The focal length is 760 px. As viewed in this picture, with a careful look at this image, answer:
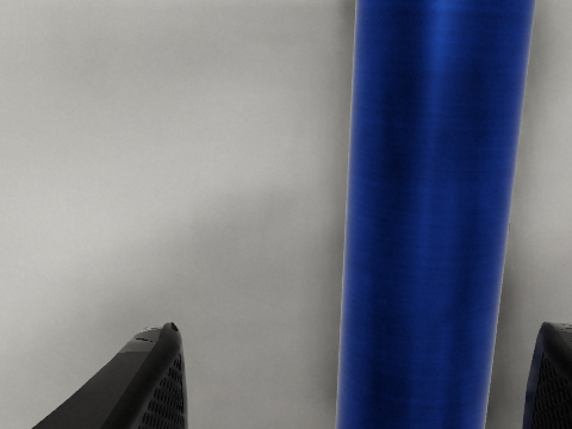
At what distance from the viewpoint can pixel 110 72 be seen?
0.481 feet

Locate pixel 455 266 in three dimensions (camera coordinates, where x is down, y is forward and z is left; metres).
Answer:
(0.008, 0.119, -0.027)

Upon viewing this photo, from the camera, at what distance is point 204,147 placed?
149 mm

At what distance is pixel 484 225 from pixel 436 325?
1.8 centimetres

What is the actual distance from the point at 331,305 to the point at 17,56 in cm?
7.8

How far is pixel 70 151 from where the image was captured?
153 millimetres

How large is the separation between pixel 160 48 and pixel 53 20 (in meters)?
0.021

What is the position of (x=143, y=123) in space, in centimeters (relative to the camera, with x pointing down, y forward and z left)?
(-1.8, 14.9, 2.8)

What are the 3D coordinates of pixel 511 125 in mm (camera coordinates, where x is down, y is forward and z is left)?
(-14, 117, -35)

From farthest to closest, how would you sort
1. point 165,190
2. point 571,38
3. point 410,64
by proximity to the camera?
1. point 165,190
2. point 571,38
3. point 410,64

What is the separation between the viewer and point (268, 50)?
14.1 cm

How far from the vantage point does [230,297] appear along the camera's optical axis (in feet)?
0.518

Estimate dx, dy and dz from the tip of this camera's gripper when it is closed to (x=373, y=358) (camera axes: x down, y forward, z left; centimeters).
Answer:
(0.0, 1.5, -0.5)

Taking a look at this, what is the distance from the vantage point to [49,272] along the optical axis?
16.2 centimetres

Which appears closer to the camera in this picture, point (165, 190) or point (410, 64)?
point (410, 64)

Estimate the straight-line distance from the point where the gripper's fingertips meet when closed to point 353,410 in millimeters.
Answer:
24

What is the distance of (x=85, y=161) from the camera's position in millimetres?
153

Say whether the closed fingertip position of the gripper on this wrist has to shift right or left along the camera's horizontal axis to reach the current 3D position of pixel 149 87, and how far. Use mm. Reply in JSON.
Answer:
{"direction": "left", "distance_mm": 36}

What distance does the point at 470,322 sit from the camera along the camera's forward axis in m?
0.124

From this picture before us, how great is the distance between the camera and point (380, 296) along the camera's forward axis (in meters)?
0.124

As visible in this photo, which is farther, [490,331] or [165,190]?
[165,190]

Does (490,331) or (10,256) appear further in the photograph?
(10,256)

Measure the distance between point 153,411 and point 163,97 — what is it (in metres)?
0.071

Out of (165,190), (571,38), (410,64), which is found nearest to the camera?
(410,64)

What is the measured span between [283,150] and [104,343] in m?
0.059
